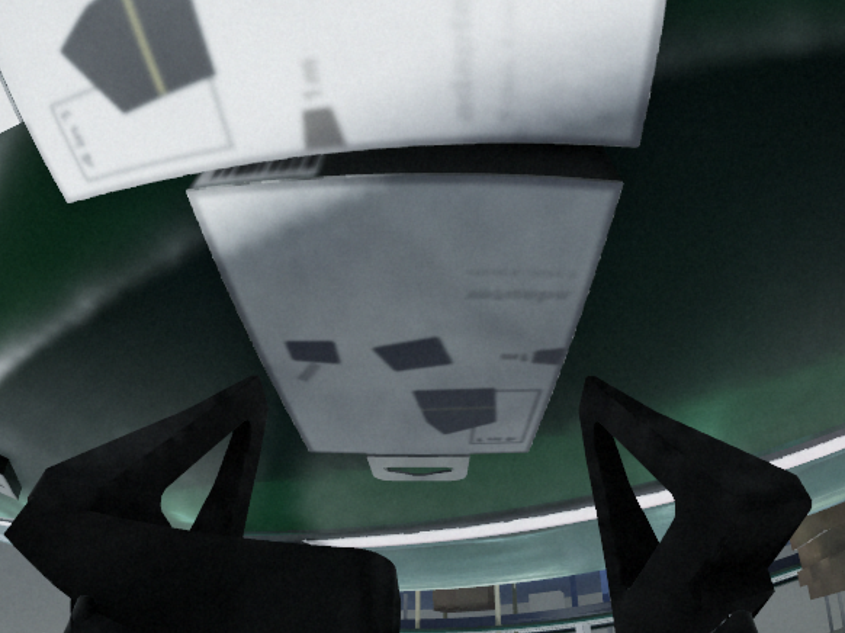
Point (524, 360) lies ahead of the gripper tips, along the gripper axis, by 0.6 cm.
Relative to the jaws, the side-to-side position of point (346, 382) is 2.5 cm to the left.
The distance from the fingertips to point (352, 410) is 3.6 cm.
Along the tool axis, point (346, 382) sits beyond the tool tip by 0.9 cm.
To bring the tool in line with point (524, 360), nudge it right.
